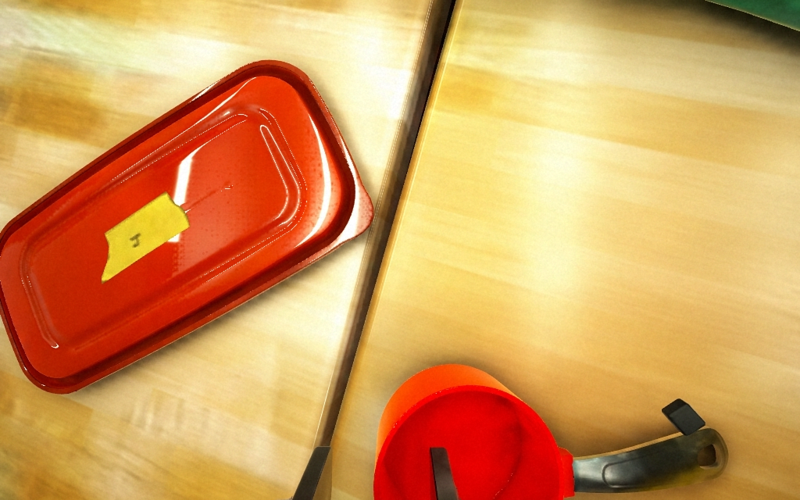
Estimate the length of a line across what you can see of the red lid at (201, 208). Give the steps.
Actual size: about 23.6 cm
Edges: (4, 325), (339, 128)
Size in pixels = sqrt((339 - 4)^2 + (325 - 128)^2) = 389 px
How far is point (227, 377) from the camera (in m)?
0.190
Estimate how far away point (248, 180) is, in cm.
17.6
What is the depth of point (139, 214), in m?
0.186
